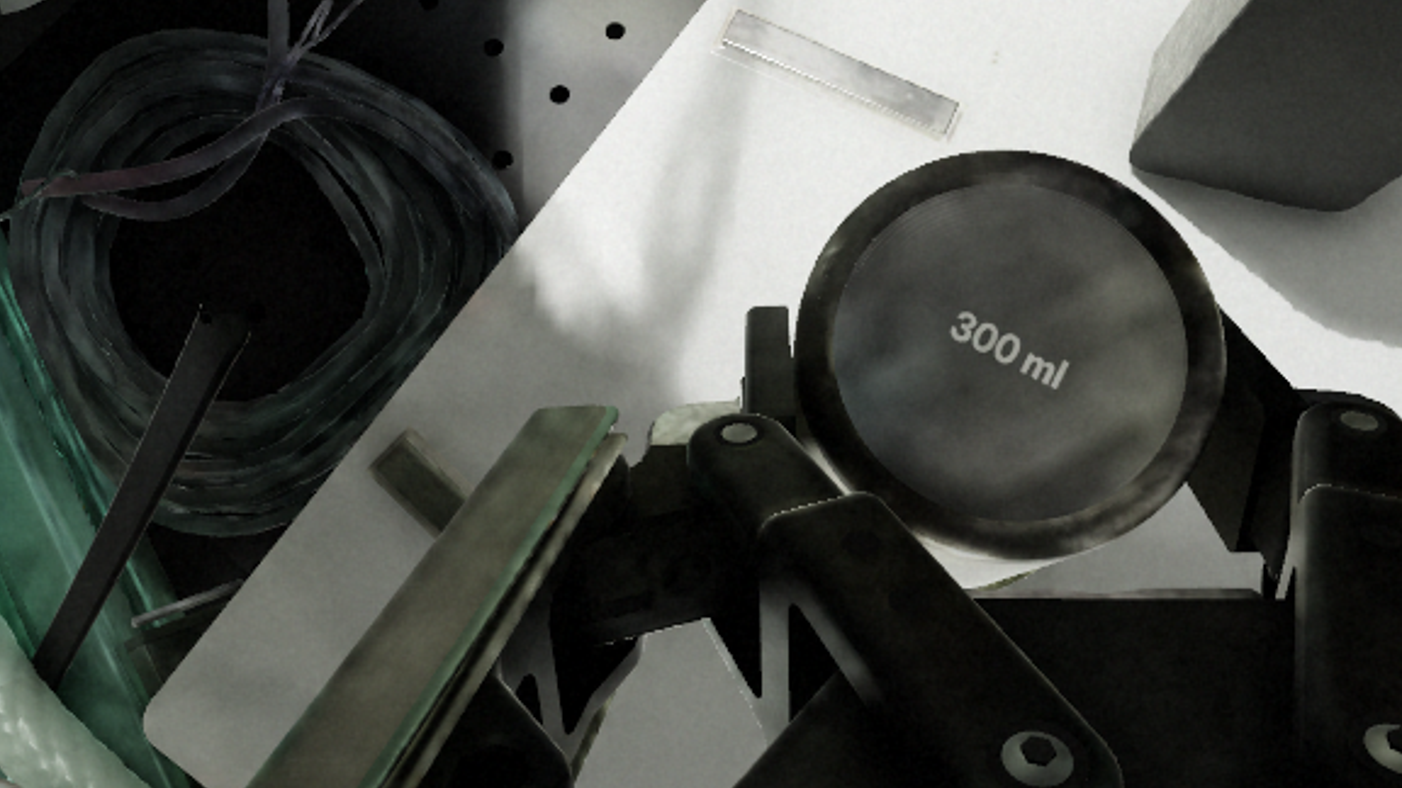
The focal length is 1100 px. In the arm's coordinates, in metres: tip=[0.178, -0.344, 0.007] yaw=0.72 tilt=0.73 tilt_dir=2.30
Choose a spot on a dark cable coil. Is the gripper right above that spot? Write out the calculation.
Dark cable coil: pixel (103, 149)
Spot straight below the gripper: (919, 433)
Error right in the picture ≈ -0.216 m
Error up in the picture ≈ 0.090 m
Picture right, in the arm's axes = (cos(yaw), sin(yaw)) = (cos(0.72), sin(0.72)) = (0.752, 0.659)
Picture up, in the arm's axes = (-sin(yaw), cos(yaw)) = (-0.659, 0.752)
Move = error right * picture right + error up * picture up = -0.216 * (0.752, 0.659) + 0.090 * (-0.659, 0.752) = (-0.222, -0.075) m
New position = tip + move = (0.178, -0.344) + (-0.222, -0.075) = (-0.044, -0.419) m
Length of the move = sqrt((-0.222)^2 + (-0.075)^2) = 0.234 m
Lined up (within 0.02 m)? 0.234 >= 0.02, so no
